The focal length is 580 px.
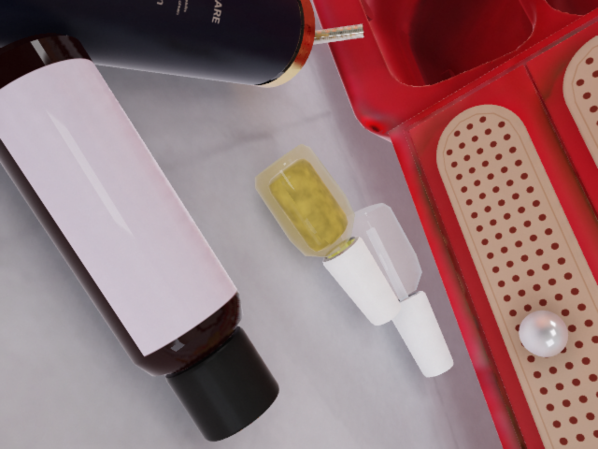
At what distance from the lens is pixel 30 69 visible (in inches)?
4.81

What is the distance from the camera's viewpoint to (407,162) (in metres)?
0.263

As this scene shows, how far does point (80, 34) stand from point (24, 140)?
0.035 meters

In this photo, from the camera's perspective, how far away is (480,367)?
0.759 ft

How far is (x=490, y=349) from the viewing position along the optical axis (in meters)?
0.235

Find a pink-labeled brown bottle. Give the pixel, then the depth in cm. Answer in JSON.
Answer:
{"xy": [143, 302], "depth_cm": 12.6}

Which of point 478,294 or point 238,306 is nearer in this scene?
point 238,306

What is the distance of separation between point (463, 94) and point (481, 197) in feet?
0.153

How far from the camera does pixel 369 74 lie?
282 millimetres

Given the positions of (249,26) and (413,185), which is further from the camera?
(413,185)

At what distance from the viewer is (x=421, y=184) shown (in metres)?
0.257

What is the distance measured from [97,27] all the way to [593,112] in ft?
0.575

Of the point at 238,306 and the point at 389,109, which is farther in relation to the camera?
the point at 389,109

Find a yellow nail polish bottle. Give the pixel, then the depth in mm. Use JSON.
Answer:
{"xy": [320, 199], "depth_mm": 207}

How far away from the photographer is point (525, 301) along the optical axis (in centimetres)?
22.3

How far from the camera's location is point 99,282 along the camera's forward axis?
0.127 m

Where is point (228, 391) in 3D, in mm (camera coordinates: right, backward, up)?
(-16, -133, -38)

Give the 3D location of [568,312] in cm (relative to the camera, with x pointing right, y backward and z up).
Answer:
(9.9, -21.3, -3.2)
